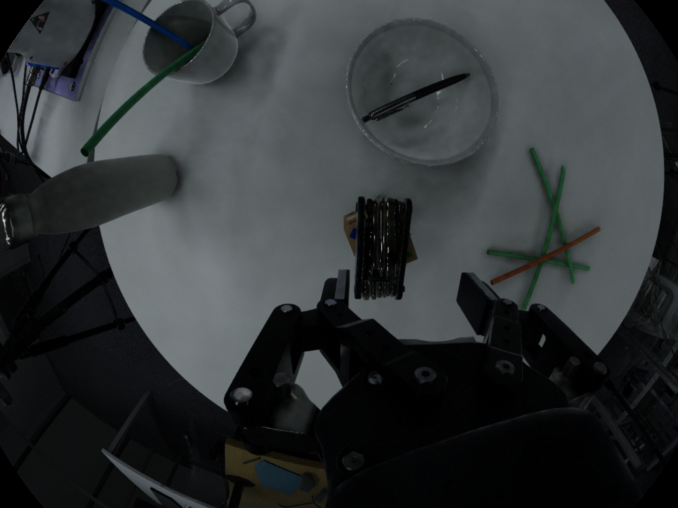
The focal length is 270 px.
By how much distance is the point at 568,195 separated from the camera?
0.997 ft

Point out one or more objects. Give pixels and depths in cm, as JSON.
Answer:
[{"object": "orange straw", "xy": [527, 266], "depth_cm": 32.2}, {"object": "grey bottle", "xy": [63, 203], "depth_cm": 14.1}, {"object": "grey ballpoint pen", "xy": [387, 109], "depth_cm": 22.5}, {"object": "green straw", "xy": [549, 228], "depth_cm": 31.0}]

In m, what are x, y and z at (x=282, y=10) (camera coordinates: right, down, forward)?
(-0.072, -0.310, 0.237)

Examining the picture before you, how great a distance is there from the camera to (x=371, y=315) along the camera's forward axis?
0.386 meters

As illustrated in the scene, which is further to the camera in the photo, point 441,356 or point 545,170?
point 545,170

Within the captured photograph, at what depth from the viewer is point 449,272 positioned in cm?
35.7

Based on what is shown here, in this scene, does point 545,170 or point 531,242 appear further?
point 531,242

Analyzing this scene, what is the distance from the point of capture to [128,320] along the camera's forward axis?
0.705 meters

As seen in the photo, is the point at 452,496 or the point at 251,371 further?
the point at 251,371

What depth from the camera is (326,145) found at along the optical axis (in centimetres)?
30.3

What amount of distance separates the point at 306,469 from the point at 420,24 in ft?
3.119

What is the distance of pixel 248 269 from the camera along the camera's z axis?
14.43 inches

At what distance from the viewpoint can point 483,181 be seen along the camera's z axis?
30.9 centimetres

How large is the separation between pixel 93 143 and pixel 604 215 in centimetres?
66.6

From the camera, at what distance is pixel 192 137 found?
30.1 centimetres

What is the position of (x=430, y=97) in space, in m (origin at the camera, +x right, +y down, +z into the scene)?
(0.108, -0.186, 0.268)

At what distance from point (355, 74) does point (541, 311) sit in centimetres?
25.1

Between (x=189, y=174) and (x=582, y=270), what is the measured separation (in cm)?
66.4
